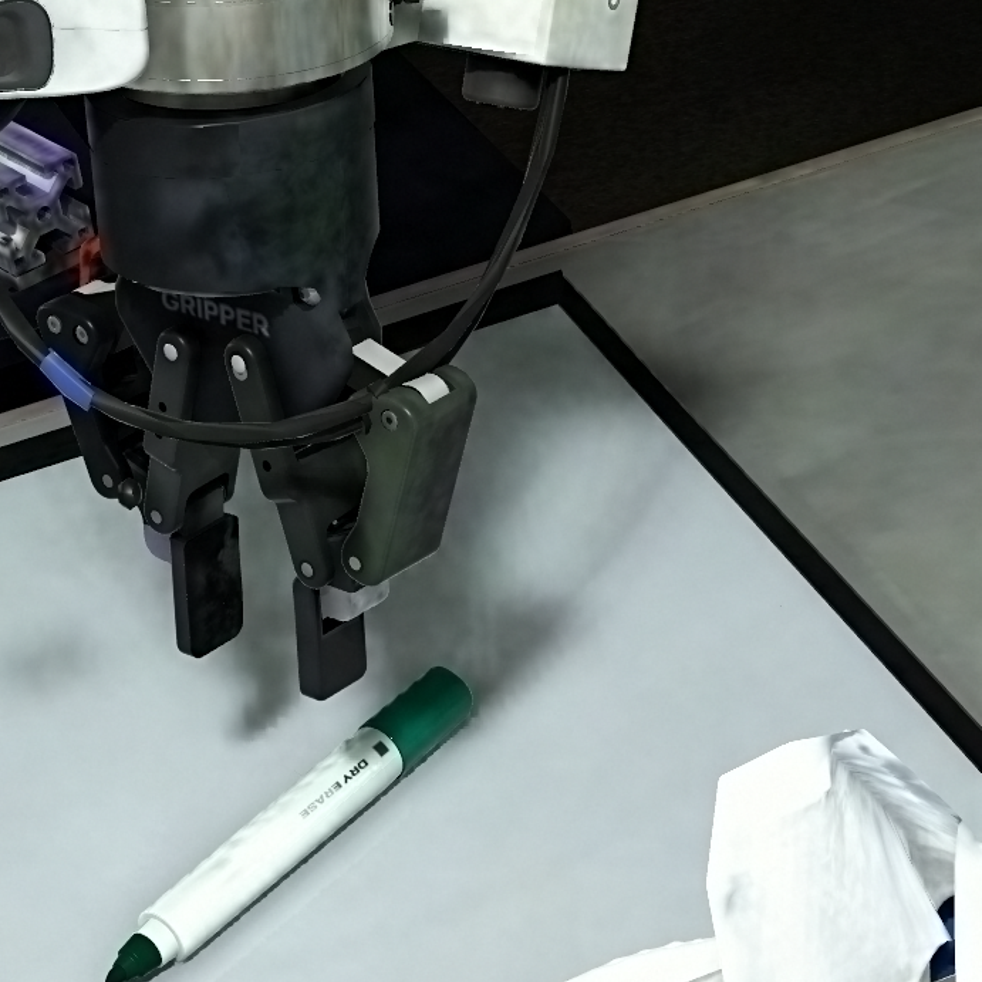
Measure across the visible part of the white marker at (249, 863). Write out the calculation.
True size ≈ 1.8 cm
Edge pixels: (229, 838), (269, 886)
Apparent size = √((269 − 229)² + (886 − 838)²) = 62 px
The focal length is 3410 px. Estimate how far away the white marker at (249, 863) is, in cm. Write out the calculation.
Depth = focal length × true size ÷ apparent size = 3410 × 1.8 ÷ 62 = 99.0 cm
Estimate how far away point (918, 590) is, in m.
1.082
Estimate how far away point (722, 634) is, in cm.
105.1
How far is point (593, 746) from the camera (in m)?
1.015
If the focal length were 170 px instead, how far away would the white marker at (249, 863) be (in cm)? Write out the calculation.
Depth = focal length × true size ÷ apparent size = 170 × 1.8 ÷ 62 = 4.9 cm
